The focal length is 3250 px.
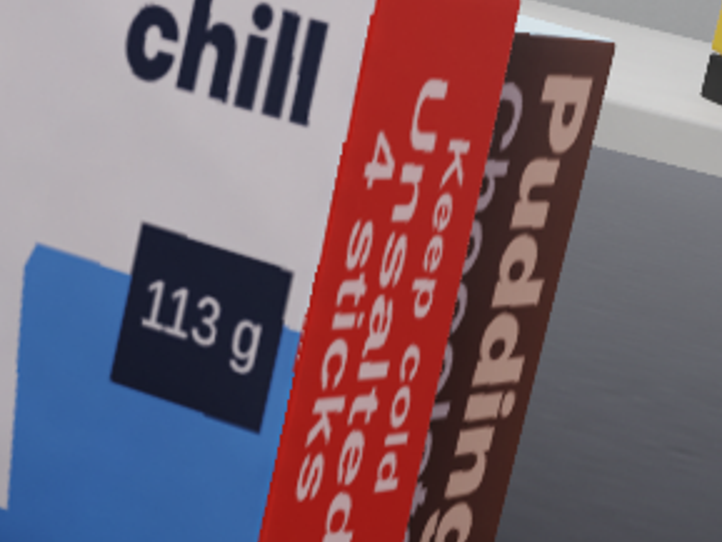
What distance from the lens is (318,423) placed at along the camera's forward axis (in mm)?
243

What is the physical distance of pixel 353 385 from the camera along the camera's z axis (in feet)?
0.806

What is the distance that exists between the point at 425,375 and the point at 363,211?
0.76 inches

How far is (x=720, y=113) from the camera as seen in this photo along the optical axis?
5.265 feet

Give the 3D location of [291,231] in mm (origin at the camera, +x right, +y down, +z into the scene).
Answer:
(-5, -3, 238)

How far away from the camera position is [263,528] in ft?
0.789

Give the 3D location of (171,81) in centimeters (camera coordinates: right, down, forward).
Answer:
(-1.4, -1.4, 24.3)

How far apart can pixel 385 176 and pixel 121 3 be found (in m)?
0.024

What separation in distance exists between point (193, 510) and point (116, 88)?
1.27 inches

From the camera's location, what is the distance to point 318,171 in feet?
0.778

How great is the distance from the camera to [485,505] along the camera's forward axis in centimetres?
28.4

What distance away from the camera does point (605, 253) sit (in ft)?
1.795

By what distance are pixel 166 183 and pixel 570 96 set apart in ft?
0.152

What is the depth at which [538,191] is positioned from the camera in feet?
0.903

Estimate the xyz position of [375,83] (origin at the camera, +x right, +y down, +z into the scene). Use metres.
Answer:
(0.001, -0.014, 0.237)

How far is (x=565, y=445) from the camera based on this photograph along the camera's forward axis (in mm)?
368

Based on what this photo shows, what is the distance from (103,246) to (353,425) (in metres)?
0.023

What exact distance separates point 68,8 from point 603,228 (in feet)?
1.116
